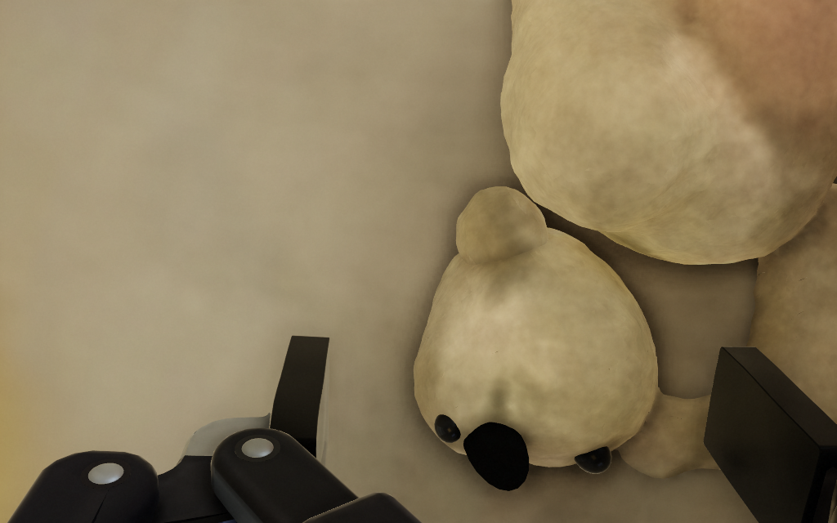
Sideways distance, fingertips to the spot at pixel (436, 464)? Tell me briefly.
It's 0.013 m left.
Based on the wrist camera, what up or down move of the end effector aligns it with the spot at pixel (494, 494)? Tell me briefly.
You need 0.040 m down.
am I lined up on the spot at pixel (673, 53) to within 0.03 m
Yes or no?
No.
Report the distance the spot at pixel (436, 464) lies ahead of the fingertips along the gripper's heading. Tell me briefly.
The spot at pixel (436, 464): 0.021 m.
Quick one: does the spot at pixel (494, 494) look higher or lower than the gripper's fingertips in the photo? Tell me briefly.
The spot at pixel (494, 494) is lower in the photo.
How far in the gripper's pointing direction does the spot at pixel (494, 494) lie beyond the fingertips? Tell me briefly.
The spot at pixel (494, 494) is 0.016 m ahead.
